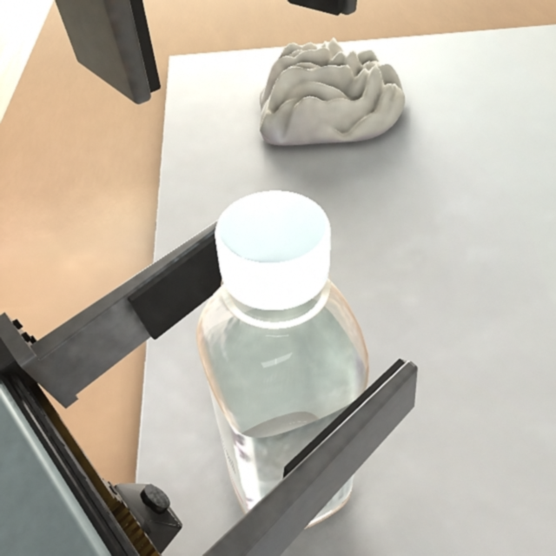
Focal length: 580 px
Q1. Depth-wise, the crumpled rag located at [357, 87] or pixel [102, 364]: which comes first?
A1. pixel [102, 364]

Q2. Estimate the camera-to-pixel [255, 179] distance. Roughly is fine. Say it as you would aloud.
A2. twenty inches

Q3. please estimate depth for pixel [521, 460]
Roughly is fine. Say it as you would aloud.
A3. thirteen inches

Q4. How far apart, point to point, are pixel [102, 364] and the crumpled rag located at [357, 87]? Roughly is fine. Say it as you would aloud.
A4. sixteen inches

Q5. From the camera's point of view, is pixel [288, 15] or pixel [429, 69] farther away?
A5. pixel [288, 15]

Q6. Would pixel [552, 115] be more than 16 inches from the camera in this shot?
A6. yes

